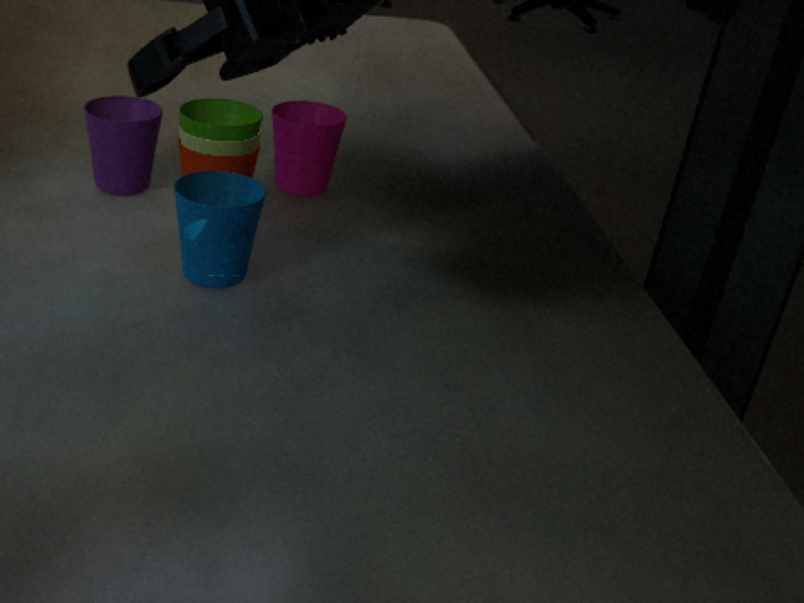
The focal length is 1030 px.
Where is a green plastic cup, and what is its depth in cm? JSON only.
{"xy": [218, 121], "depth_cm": 100.2}
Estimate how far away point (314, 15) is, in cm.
80.9
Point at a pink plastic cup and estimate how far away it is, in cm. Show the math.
Pixel: (297, 158)
Endpoints: (274, 149), (337, 149)
Span in the image = 337 - 274 = 63 px
Actual span ~ 6.6 cm
Distance from the camera = focal length * actual span / span in the image = 1030 * 6.6 / 63 = 107.9 cm
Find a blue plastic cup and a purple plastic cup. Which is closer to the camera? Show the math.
Blue plastic cup: at (211, 211), depth ~ 84.5 cm
Purple plastic cup: at (121, 133), depth ~ 100.5 cm
Depths: 84.5 < 100.5
Closer to the camera: blue plastic cup
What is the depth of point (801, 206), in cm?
105.6
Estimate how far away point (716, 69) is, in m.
1.105
